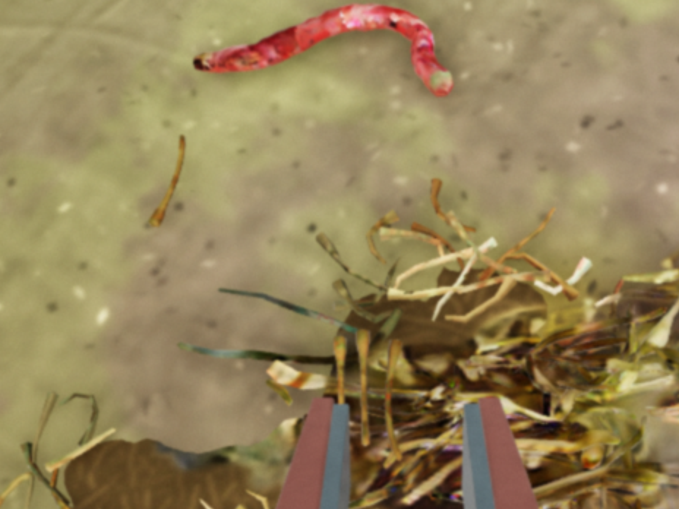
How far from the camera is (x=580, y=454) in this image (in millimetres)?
296

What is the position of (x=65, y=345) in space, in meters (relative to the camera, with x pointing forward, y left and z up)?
(0.345, 0.089, -0.030)

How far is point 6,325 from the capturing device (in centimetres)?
35.2

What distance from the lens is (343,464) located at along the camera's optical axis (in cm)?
18.6

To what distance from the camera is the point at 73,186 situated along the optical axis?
0.372m

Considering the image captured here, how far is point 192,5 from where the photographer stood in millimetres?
397

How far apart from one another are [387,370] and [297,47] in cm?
12.5

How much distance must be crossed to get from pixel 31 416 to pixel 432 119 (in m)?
0.163

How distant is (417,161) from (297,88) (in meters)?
0.054

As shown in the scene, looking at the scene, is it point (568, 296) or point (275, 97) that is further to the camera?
point (275, 97)

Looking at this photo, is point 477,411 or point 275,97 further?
point 275,97

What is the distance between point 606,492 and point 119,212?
0.612ft

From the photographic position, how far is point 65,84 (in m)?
0.392

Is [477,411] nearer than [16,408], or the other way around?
[477,411]

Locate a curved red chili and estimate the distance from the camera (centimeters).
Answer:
(237, 60), 37.2 centimeters

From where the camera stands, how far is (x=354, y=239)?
1.122ft

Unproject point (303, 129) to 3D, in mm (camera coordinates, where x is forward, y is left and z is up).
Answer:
(364, 12, 43)

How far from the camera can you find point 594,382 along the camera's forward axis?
0.993ft
